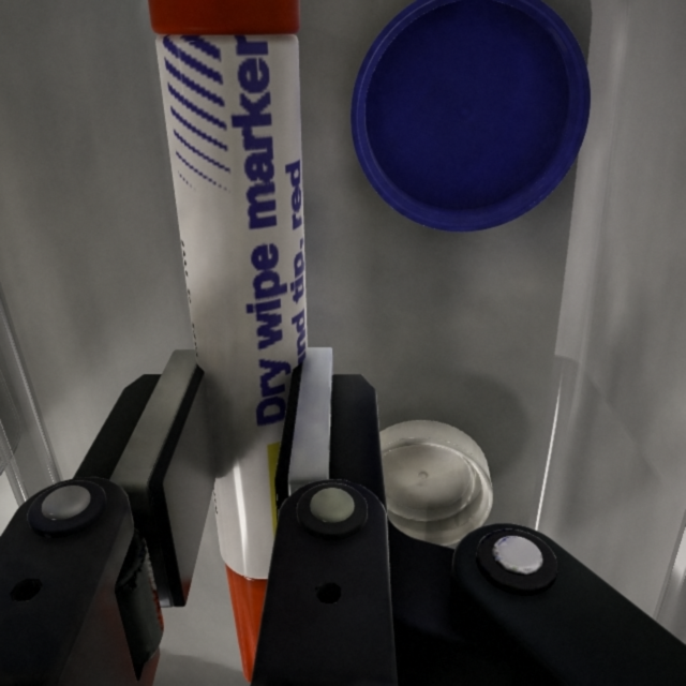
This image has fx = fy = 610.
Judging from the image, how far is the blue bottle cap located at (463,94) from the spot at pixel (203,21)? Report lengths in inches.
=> 2.2 in
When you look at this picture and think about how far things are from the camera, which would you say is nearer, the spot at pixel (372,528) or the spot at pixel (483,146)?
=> The spot at pixel (372,528)
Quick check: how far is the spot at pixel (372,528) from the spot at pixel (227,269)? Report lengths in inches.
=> 1.6 in
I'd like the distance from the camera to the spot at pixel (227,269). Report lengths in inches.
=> 3.3 in
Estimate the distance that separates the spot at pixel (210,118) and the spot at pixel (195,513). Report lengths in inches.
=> 2.1 in
